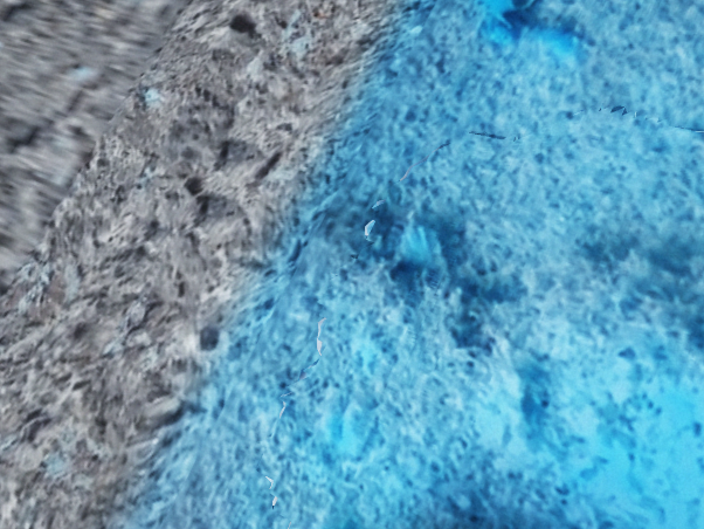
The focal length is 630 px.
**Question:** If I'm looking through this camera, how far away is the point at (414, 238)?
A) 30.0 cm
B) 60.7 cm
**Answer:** A

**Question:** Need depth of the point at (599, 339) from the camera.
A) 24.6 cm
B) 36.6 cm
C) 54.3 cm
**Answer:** A

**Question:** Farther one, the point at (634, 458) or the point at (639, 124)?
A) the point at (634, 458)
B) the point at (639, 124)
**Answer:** B

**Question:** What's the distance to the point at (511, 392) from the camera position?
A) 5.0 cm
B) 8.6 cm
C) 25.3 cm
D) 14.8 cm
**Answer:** C

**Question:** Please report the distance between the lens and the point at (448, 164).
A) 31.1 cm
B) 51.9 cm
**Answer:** A

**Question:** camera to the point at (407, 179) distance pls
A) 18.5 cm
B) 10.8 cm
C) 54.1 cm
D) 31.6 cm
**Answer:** D

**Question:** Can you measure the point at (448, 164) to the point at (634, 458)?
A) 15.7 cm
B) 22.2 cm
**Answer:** A

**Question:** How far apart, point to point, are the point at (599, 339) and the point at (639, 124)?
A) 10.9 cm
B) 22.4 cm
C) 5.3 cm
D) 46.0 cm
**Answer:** A

